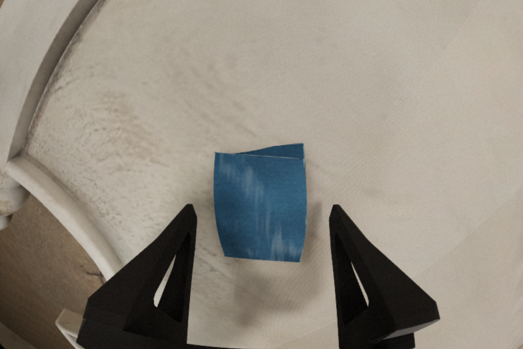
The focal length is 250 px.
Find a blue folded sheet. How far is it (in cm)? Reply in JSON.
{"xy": [245, 200], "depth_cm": 14.0}
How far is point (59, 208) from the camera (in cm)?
13.4
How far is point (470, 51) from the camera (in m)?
0.118
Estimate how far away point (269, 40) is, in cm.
12.0
